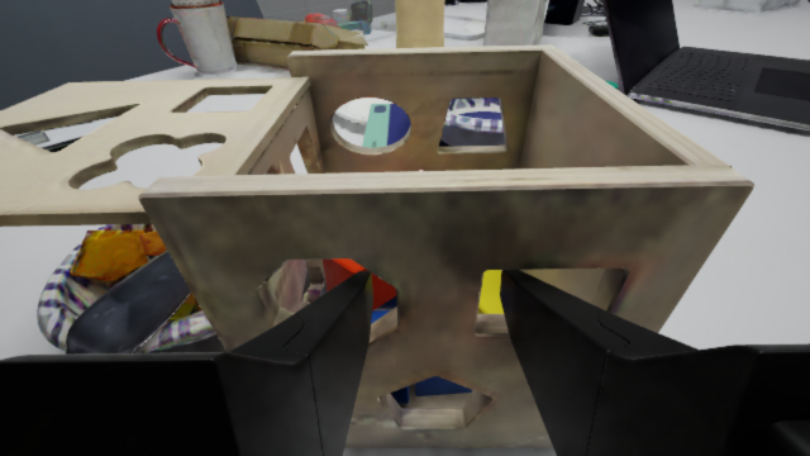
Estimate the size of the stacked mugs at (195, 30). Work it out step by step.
Physical span: about 11.5 cm
Endpoints: (194, 5), (197, 72)
Span in pixels = sqrt((197 - 194)^2 + (72 - 5)^2) = 67 px
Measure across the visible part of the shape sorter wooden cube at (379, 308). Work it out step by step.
Physical span: about 19.1 cm
Endpoints: (374, 49), (382, 448)
Span in pixels = sqrt((382 - 374)^2 + (448 - 49)^2) = 399 px
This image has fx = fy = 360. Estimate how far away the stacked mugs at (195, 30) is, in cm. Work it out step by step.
Depth = focal length * physical span / span in pixels = 360 * 11.5 / 67 = 61.8 cm
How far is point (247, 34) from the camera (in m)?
0.666
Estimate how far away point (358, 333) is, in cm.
9.0
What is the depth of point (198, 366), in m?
0.037
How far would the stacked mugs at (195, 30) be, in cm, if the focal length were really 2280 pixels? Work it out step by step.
Depth = focal length * physical span / span in pixels = 2280 * 11.5 / 67 = 391.3 cm
